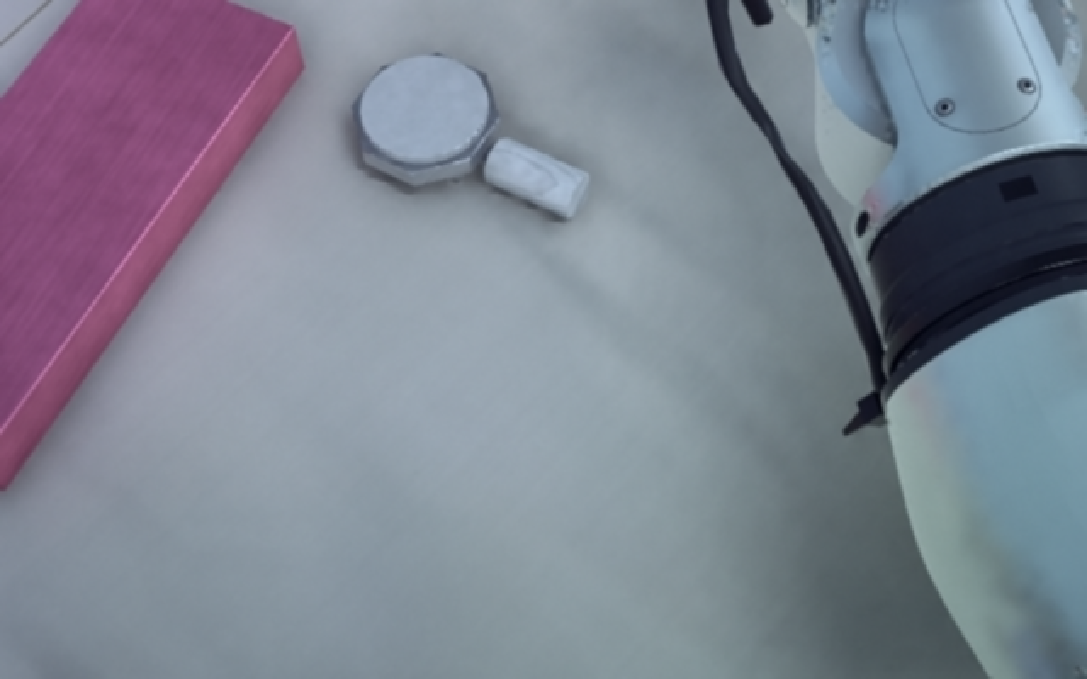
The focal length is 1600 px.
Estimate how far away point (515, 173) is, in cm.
49.1
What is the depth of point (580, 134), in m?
0.515
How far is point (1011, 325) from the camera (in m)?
0.308
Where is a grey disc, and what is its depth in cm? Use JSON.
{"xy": [440, 106], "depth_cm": 49.7}
